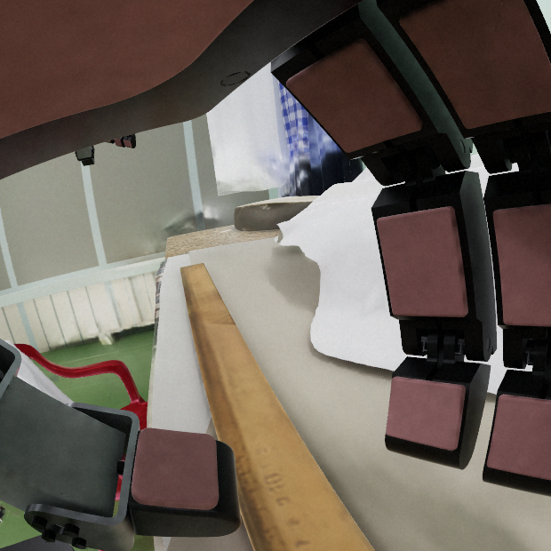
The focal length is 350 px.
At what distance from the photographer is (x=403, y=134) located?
7.5 centimetres

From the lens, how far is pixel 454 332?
94 millimetres

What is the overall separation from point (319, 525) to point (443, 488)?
0.050 metres

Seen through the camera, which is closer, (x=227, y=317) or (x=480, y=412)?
(x=480, y=412)

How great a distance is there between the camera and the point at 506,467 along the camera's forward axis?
0.067 metres

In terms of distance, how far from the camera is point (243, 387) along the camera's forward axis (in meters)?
0.185

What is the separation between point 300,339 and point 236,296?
0.413ft

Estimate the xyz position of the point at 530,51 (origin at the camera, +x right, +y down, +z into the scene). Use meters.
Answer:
(0.044, -0.040, 0.041)

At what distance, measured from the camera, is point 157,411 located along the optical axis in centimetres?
18.0

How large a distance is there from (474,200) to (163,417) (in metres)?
0.177

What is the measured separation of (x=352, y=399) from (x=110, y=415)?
0.124m

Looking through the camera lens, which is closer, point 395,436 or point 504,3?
point 504,3

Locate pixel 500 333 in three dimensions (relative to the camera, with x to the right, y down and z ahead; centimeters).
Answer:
(13.0, 3.3, 17.2)

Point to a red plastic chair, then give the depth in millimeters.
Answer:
(141, 406), 1025 millimeters

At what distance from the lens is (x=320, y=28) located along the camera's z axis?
64 mm

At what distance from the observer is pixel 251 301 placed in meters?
0.335

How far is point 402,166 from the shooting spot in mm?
93

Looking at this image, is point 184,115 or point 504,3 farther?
point 184,115
